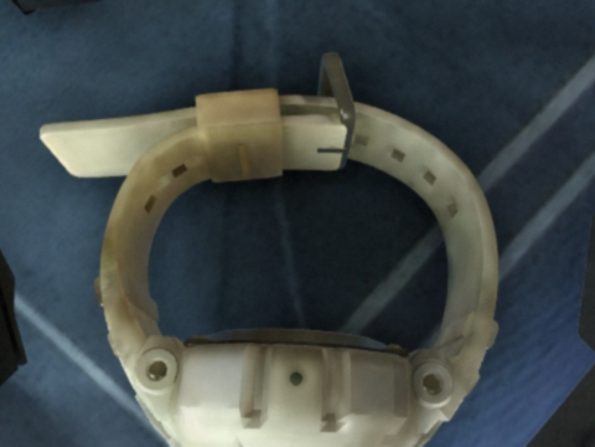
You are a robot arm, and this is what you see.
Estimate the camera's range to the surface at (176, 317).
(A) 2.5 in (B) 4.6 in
(B)
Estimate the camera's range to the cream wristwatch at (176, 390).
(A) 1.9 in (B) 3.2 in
(B)
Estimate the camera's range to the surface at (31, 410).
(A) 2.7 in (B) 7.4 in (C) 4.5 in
(C)
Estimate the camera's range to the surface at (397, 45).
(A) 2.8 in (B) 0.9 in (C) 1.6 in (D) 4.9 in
(D)
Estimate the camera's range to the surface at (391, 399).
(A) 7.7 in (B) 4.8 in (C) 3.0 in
(C)
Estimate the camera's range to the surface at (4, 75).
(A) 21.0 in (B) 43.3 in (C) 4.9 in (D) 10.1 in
(C)
